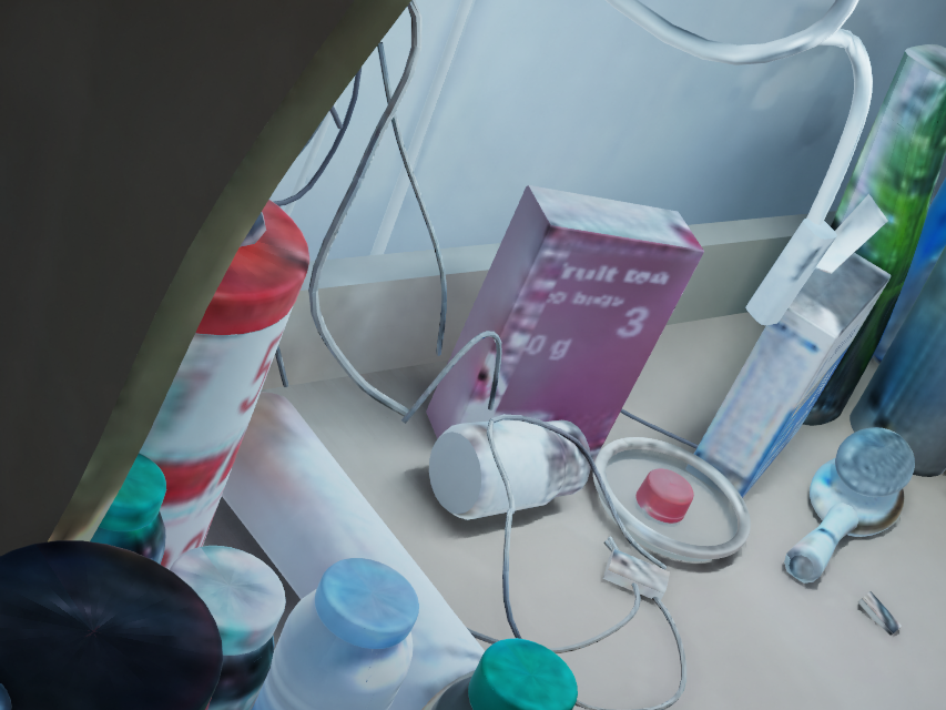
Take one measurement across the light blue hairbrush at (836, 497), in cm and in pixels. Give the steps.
True size ≈ 5.3 cm
Endpoints: (814, 477), (877, 533)
Size in the image = sqrt((877 - 814)^2 + (533 - 477)^2) = 84 px
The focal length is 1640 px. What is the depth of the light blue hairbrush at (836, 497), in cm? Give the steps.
Distance = focal length * true size / size in the image = 1640 * 5.3 / 84 = 103.5 cm
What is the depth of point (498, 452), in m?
0.864
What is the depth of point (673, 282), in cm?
90.0
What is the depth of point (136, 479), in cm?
65.1
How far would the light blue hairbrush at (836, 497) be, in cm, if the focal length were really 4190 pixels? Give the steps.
Distance = focal length * true size / size in the image = 4190 * 5.3 / 84 = 264.4 cm
